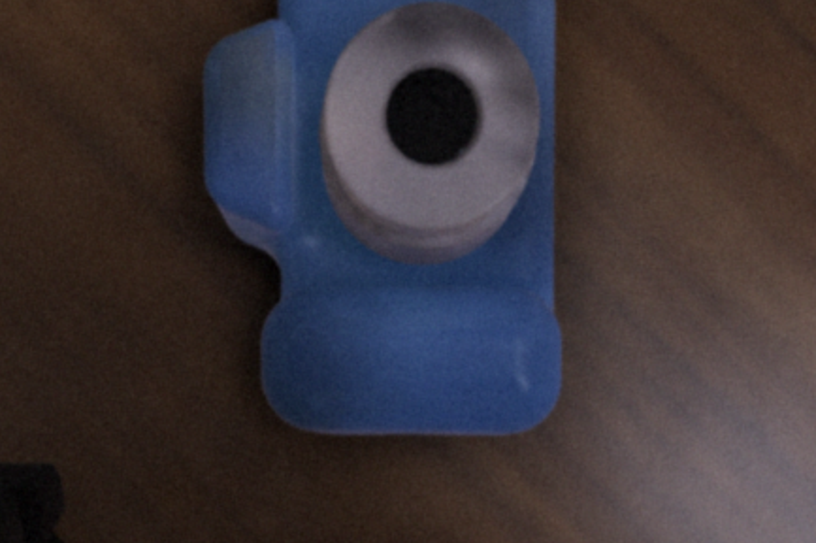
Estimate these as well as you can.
fingertip distance (the point at [359, 76]):
6.1cm
end effector line-up move for the point at [409, 264]:
0.2cm left, then 0.9cm up
the point at [409, 264] along-axis offset from the gripper tips:
6.1cm
